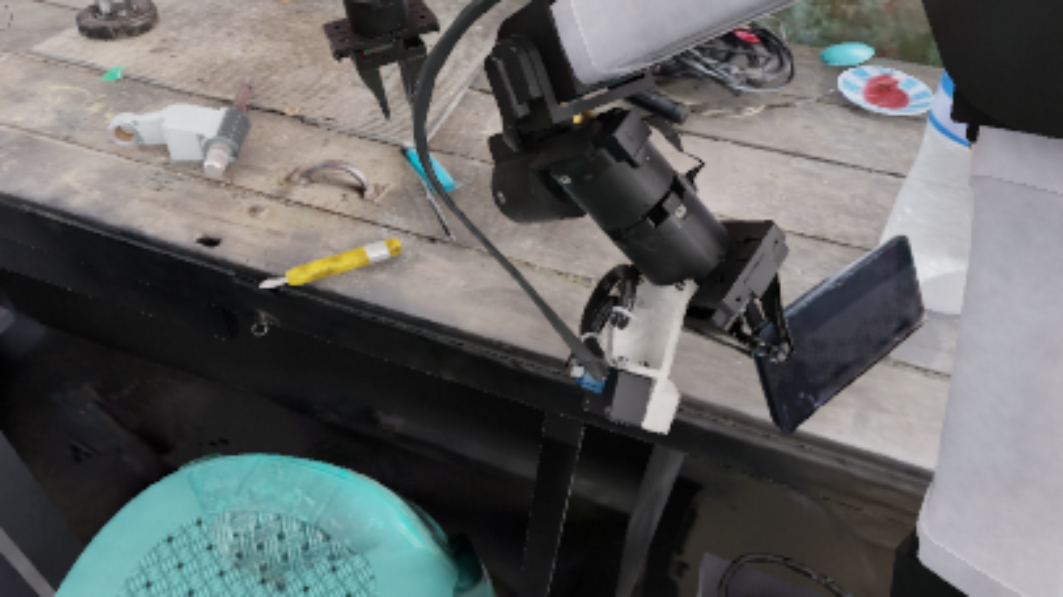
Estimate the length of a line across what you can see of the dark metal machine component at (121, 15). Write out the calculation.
True span ≈ 11.1 cm
Edges: (78, 15), (159, 15)
Apparent span = 159 − 78 = 81 px
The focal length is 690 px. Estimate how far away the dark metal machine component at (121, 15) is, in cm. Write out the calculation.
Distance = focal length × true span / apparent span = 690 × 11.1 / 81 = 94.6 cm
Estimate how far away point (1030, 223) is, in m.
0.213
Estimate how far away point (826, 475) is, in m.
0.518
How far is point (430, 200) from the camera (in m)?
0.686
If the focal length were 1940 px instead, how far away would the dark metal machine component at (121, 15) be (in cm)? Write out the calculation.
Distance = focal length × true span / apparent span = 1940 × 11.1 / 81 = 265.9 cm
